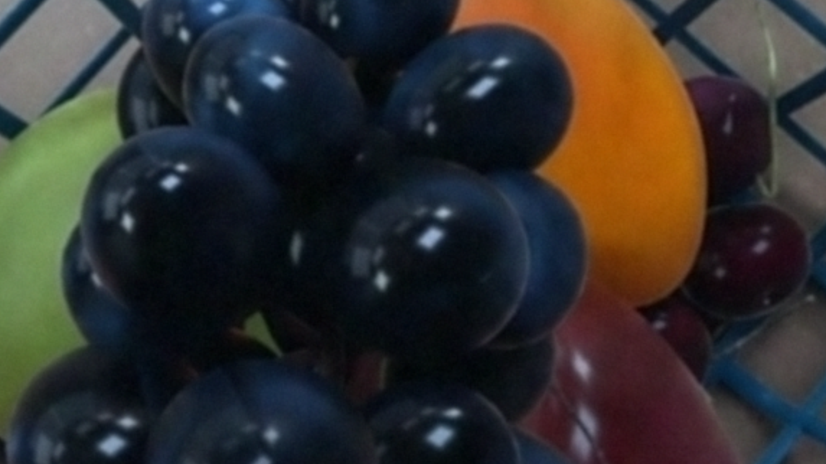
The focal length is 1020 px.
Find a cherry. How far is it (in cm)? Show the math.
Location: (773, 255)
Opposite edges: (683, 291), (801, 226)
Apparent size = sqrt((801 - 683)^2 + (291 - 226)^2) = 135 px
True size: about 2.7 cm
Depth = focal length * true size / apparent size = 1020 * 2.7 / 135 = 20.4 cm
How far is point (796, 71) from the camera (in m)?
0.235
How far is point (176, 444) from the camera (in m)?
0.065
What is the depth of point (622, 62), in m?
0.183
